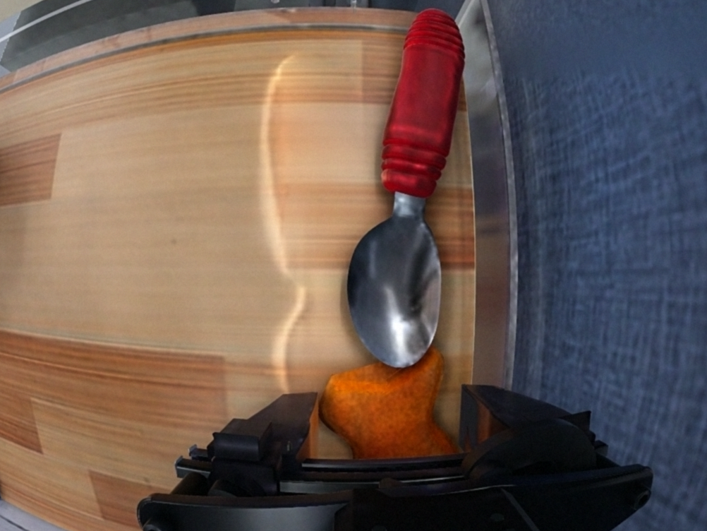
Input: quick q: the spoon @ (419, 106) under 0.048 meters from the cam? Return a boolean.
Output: false
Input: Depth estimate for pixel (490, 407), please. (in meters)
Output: 0.084 meters
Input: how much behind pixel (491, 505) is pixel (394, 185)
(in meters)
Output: 0.073 meters
